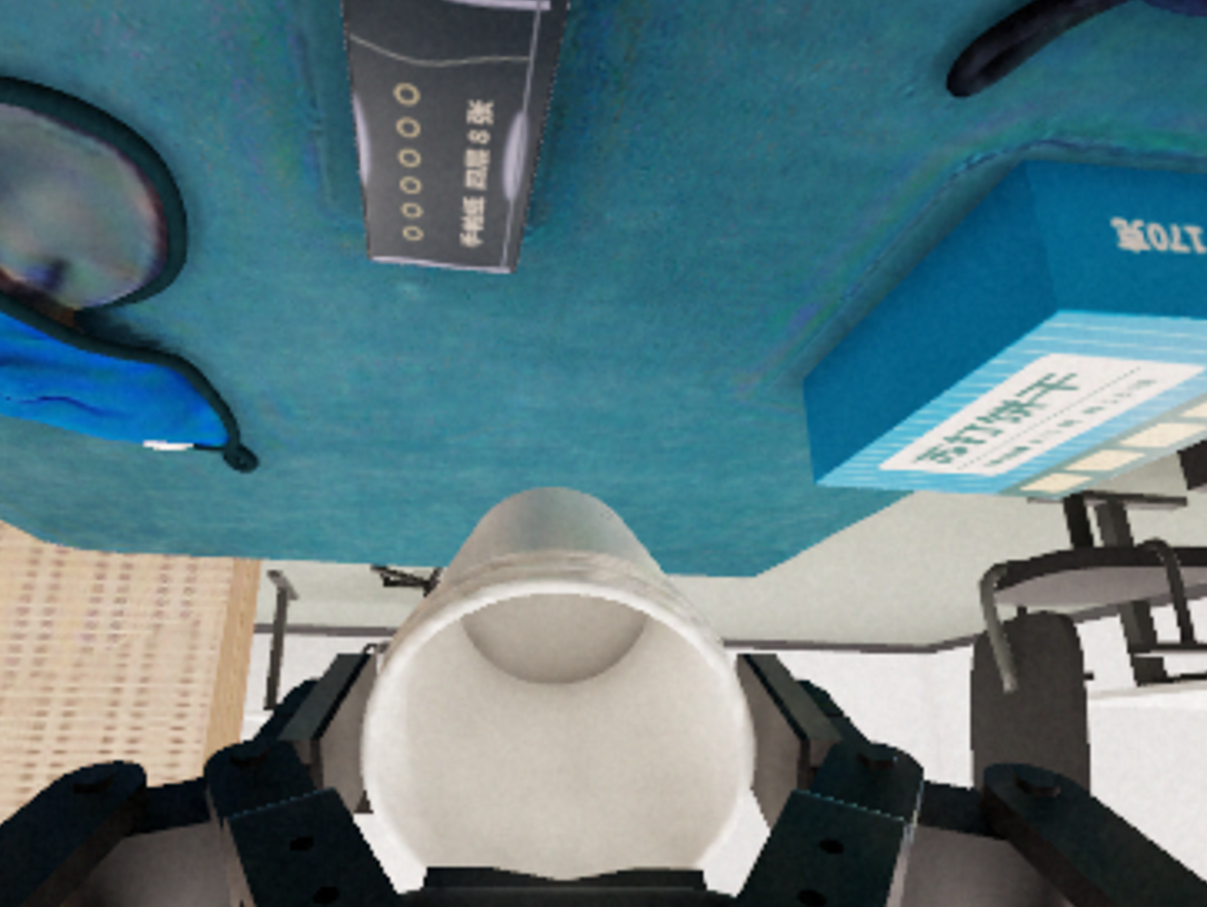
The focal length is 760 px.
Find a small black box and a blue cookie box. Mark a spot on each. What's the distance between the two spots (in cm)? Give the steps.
Small black box: at (485, 1), depth ≈ 17.2 cm
Blue cookie box: at (1055, 278), depth ≈ 23.4 cm
Offset in the image plane ≈ 17.7 cm
Depth offset = 23.4 - 17.2 = 6.2 cm
Distance = sqrt(offset in the image plane^2 + depth offset^2) = sqrt(17.7^2 + 6.2^2) = 18.8 cm
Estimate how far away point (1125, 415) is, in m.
0.298
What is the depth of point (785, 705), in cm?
12.3
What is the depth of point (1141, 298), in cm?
23.5
